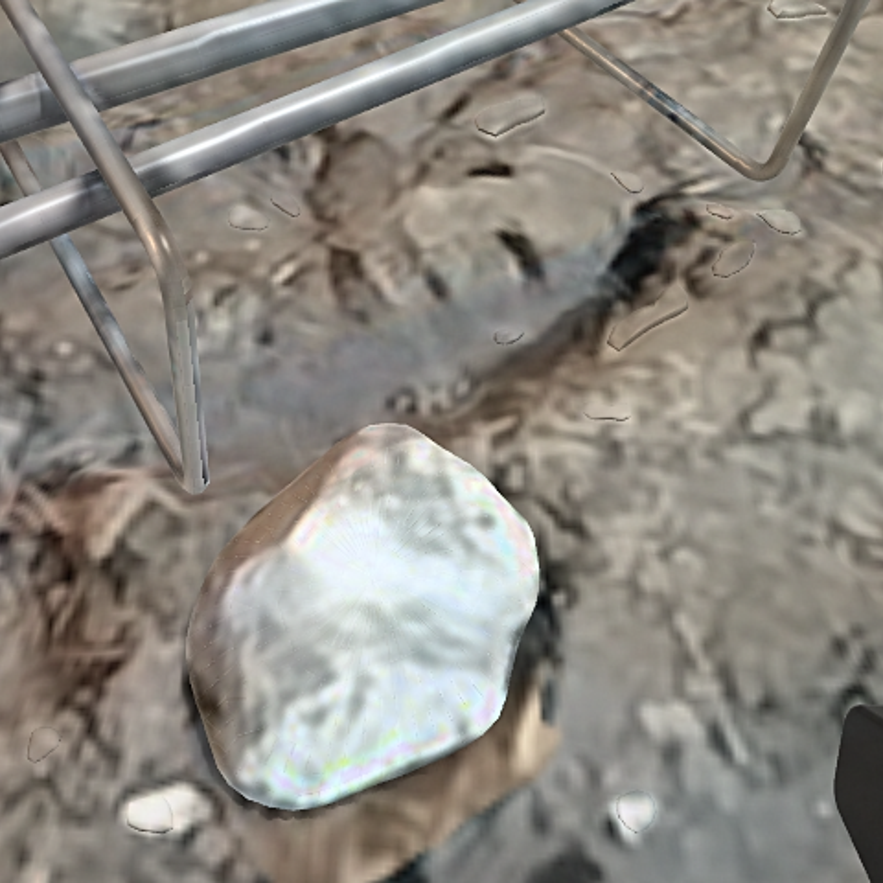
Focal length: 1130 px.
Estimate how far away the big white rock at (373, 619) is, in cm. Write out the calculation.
Physical size ≈ 13.9 cm
Opposite edges: (217, 768), (503, 496)
Apparent size = √((503 − 217)² + (768 − 496)²) = 395 px
Distance = focal length × physical size ÷ apparent size = 1130 × 13.9 ÷ 395 = 39.8 cm
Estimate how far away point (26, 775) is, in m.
0.355
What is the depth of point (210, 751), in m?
0.364
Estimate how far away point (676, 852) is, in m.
0.350
